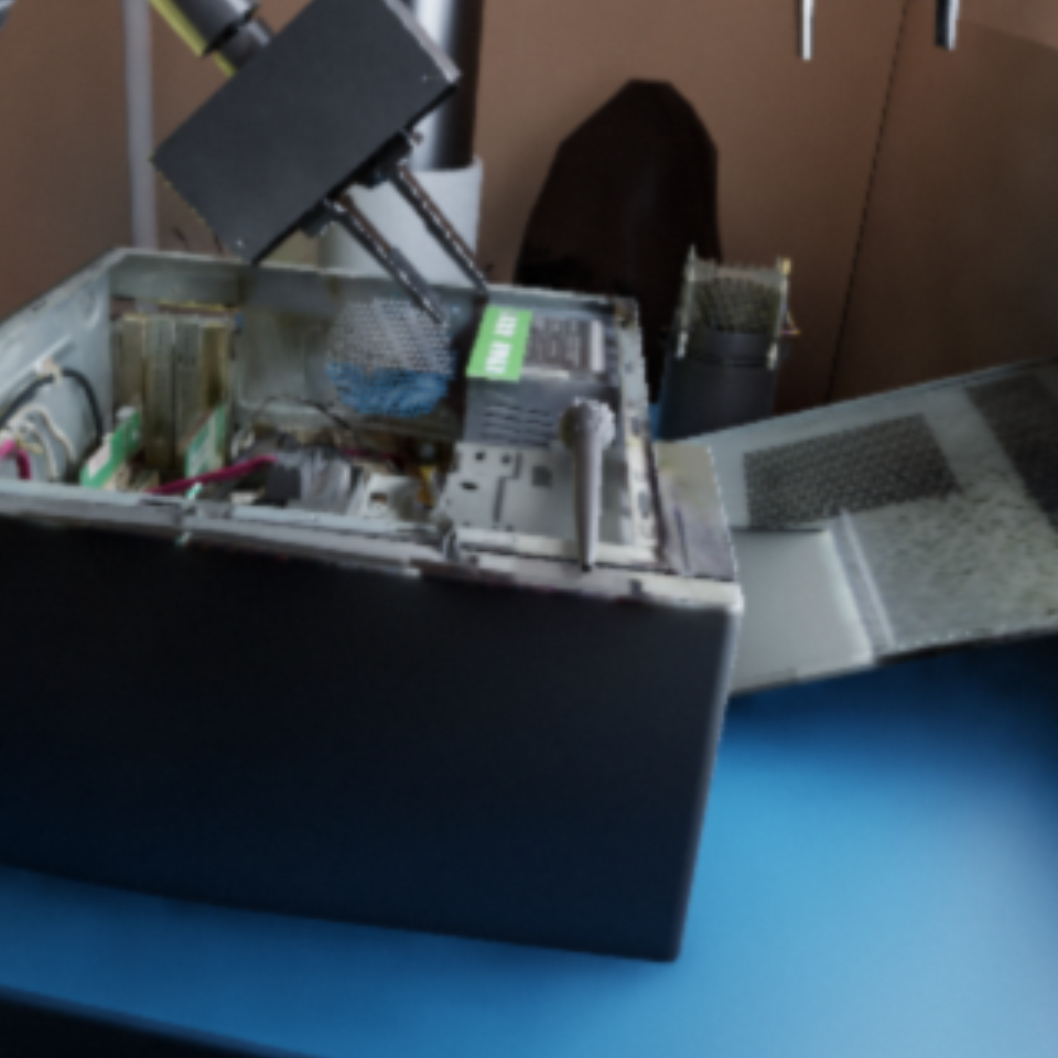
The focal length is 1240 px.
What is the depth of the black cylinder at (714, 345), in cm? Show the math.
Actual size ~ 10.8 cm
Endpoints: (658, 343), (789, 348)
Size in pixels = sqrt((789 - 658)**2 + (348 - 343)**2) = 131 px
Depth = focal length * actual size / size in pixels = 1240 * 10.8 / 131 = 102.2 cm
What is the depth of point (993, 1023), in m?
0.499
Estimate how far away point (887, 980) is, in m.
0.516
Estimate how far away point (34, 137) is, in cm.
216.7
